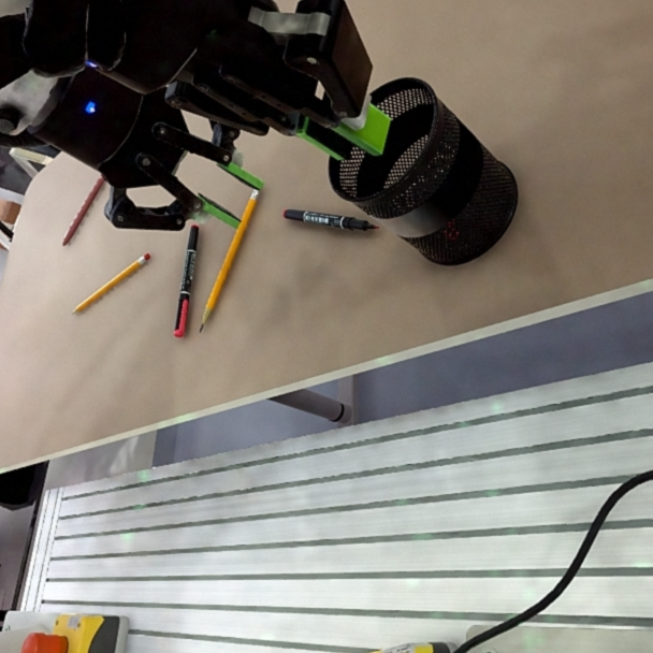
**Depth of the yellow-orange writing utensil at (117,279) from the viewer?**
780 mm

**Depth to the pencil at (248,213), please.**
618 mm

**What distance is the black mesh pen holder at (479,179) from the camera at?**
373 mm

**Distance, the black mesh pen holder at (479,179) to the yellow-orange writing utensil at (117,279)?**
544 mm

**Is the dusty pink pen at (77,219) or is the spot at pixel (526,591) the farther one from the camera?**
the dusty pink pen at (77,219)

**From this vantage point, how far off is the spot at pixel (267,392)?**
524 mm

